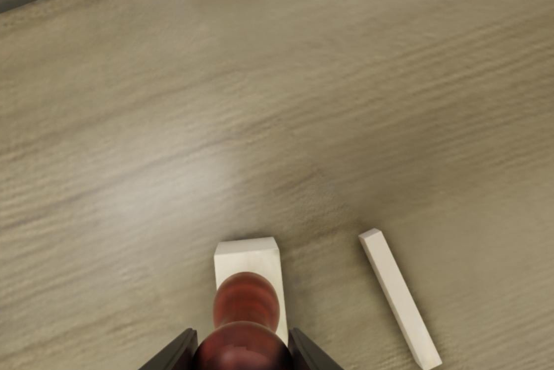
Query: Can you tell how far the wooden stick is from the camera? Reply in plain English.
Result: From the viewpoint of this photo, the wooden stick is 18.1cm away.
Query: Tell me whether the wooden stick is left or right of the end effector. Reply in plain English.
Result: With the gripper as reference, the wooden stick sits to the right.
